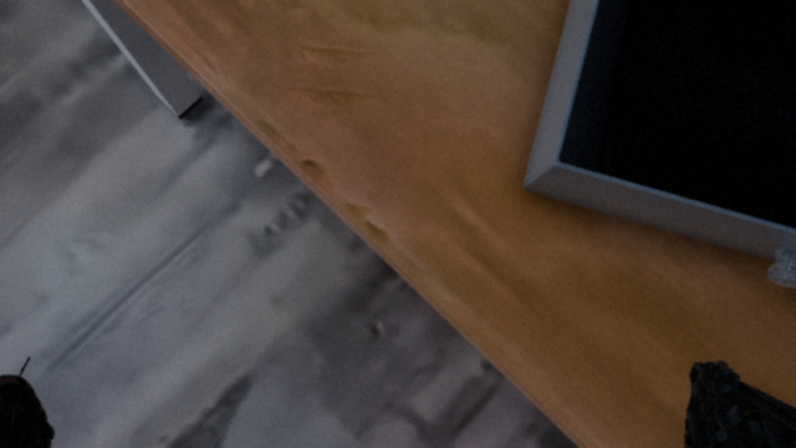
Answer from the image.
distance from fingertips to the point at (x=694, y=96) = 260 millimeters
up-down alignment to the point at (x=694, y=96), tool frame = down: 26 millimeters
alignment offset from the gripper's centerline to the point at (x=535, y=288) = right: 74 millimeters; down: 113 millimeters
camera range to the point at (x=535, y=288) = 327 millimeters
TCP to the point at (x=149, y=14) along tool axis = 279 millimeters
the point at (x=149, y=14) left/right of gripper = left
